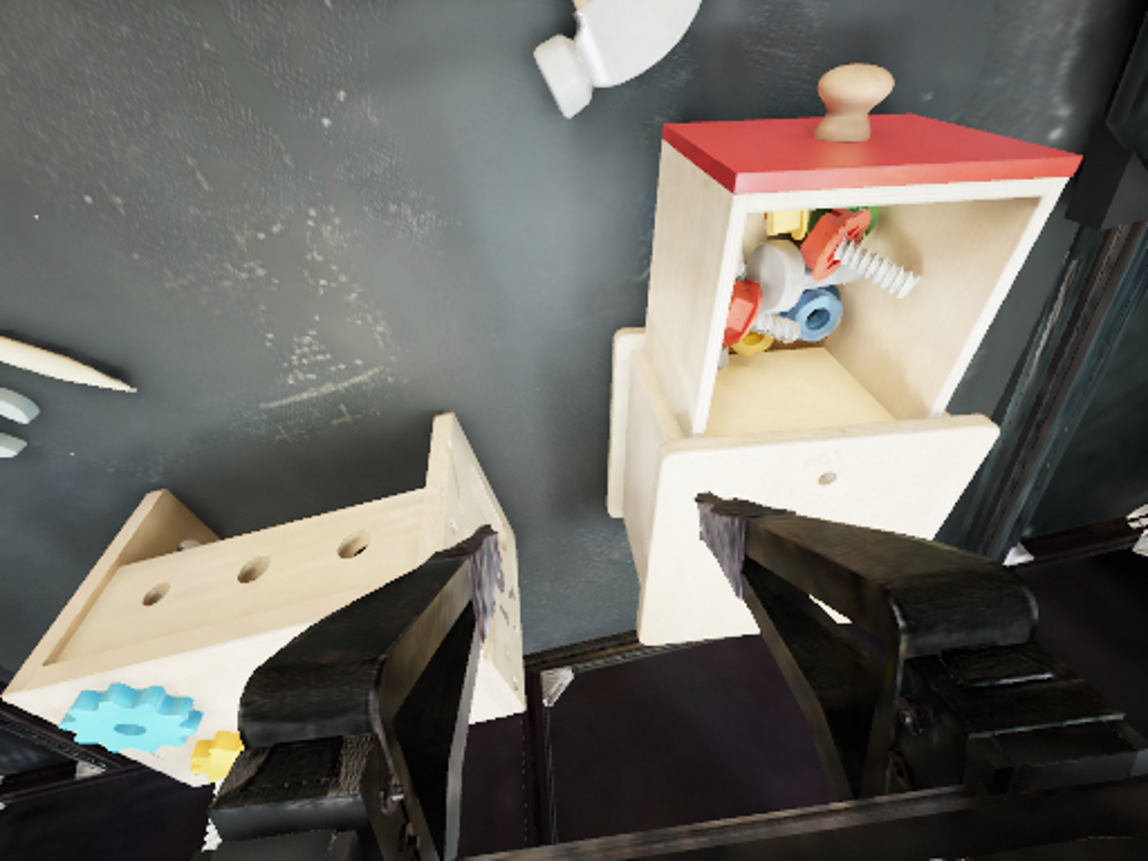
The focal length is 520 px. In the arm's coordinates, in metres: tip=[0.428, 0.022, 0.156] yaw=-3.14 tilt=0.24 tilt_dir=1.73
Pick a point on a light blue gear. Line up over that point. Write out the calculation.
Light blue gear: at (146, 711)
Spot straight below the gripper: (552, 294)
Gap right in the picture ≈ -0.209 m
Gap up in the picture ≈ -0.108 m
Picture right, in the arm's axes = (cos(yaw), sin(yaw)) = (cos(-3.14), sin(-3.14)) = (-1.000, -0.002)
Picture up, in the arm's axes = (-sin(yaw), cos(yaw)) = (0.002, -1.000)
Move = gap right × picture right + gap up × picture up = -0.209 × (-1.000, -0.002) + (-0.108) × (0.002, -1.000) = (0.209, 0.108) m
New position = tip + move = (0.428, 0.022) + (0.209, 0.108) = (0.637, 0.130) m
Distance to move = √(0.209² + 0.108²) = 0.235 m
Lined up before moving (within 0.02 m)? 0.235 ≥ 0.02, so no
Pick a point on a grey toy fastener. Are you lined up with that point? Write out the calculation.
Grey toy fastener: at (779, 281)
Spot straight below the gripper: (552, 294)
Gap right in the picture ≈ 0.104 m
Gap up in the picture ≈ 0.011 m
Picture right, in the arm's axes = (cos(yaw), sin(yaw)) = (cos(-3.14), sin(-3.14)) = (-1.000, -0.002)
Picture up, in the arm's axes = (-sin(yaw), cos(yaw)) = (0.002, -1.000)
Move = gap right × picture right + gap up × picture up = 0.104 × (-1.000, -0.002) + 0.011 × (0.002, -1.000) = (-0.104, -0.011) m
New position = tip + move = (0.428, 0.022) + (-0.104, -0.011) = (0.324, 0.011) m
Distance to move = √((-0.104)² + (-0.011)²) = 0.105 m
Lined up (within 0.02 m)? 0.105 ≥ 0.02, so no
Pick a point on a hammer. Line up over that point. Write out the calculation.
Hammer: at (613, 54)
Spot straight below the gripper: (552, 294)
Gap right in the picture ≈ 0.033 m
Gap up in the picture ≈ 0.103 m
Picture right, in the arm's axes = (cos(yaw), sin(yaw)) = (cos(-3.14), sin(-3.14)) = (-1.000, -0.002)
Picture up, in the arm's axes = (-sin(yaw), cos(yaw)) = (0.002, -1.000)
Move = gap right × picture right + gap up × picture up = 0.033 × (-1.000, -0.002) + 0.103 × (0.002, -1.000) = (-0.033, -0.103) m
New position = tip + move = (0.428, 0.022) + (-0.033, -0.103) = (0.395, -0.081) m
Distance to move = √((-0.033)² + (-0.103)²) = 0.108 m
Lined up before moving (within 0.02 m)? 0.108 ≥ 0.02, so no
